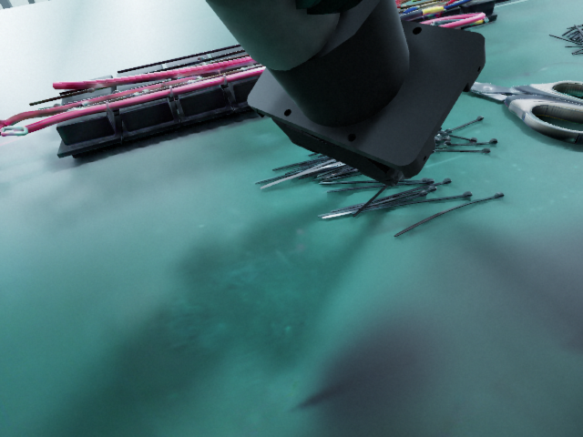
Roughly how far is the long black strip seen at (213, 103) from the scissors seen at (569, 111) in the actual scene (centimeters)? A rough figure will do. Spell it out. Thirty centimetres.
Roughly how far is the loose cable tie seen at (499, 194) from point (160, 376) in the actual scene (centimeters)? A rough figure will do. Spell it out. Twenty-four centimetres.
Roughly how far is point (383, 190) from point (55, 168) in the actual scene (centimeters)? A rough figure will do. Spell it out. Twenty-nine centimetres.
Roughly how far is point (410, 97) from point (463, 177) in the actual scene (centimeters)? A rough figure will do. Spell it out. Fourteen centimetres.
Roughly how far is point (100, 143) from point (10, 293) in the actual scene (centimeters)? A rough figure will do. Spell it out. Fifteen centimetres.
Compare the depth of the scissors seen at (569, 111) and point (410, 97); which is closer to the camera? Point (410, 97).
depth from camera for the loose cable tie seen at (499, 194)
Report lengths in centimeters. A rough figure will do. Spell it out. Twenty-five centimetres.
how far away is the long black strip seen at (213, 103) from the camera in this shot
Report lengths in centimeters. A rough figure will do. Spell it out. Thirty-five centimetres.
